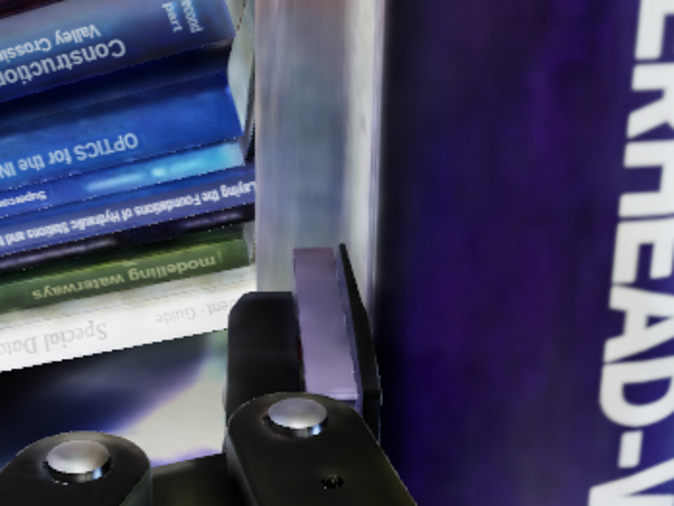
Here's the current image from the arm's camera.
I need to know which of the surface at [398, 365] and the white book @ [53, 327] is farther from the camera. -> The white book @ [53, 327].
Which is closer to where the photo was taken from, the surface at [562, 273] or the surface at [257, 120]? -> The surface at [562, 273].
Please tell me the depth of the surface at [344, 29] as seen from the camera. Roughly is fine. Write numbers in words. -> Sixteen centimetres.
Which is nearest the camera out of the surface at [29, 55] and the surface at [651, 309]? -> The surface at [651, 309].
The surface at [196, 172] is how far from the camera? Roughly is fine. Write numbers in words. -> Fifty-six centimetres.
